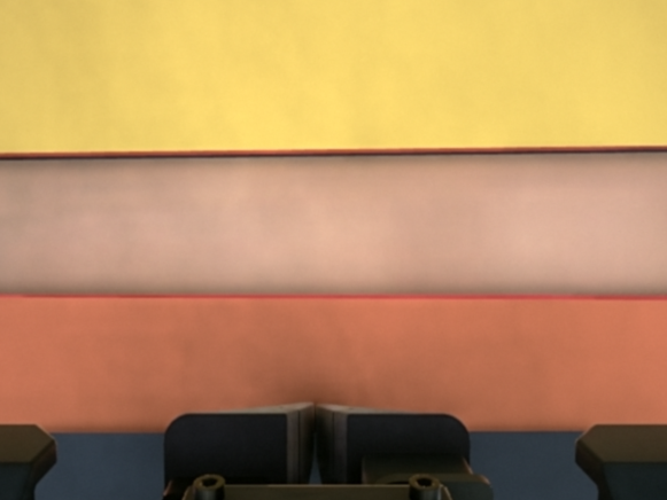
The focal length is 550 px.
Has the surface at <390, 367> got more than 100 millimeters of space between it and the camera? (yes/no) yes
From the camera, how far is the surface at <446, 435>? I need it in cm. 13.0
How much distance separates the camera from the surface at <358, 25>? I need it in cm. 19.0
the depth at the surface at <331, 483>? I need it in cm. 15.4
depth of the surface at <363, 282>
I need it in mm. 202
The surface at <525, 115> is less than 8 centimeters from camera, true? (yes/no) no
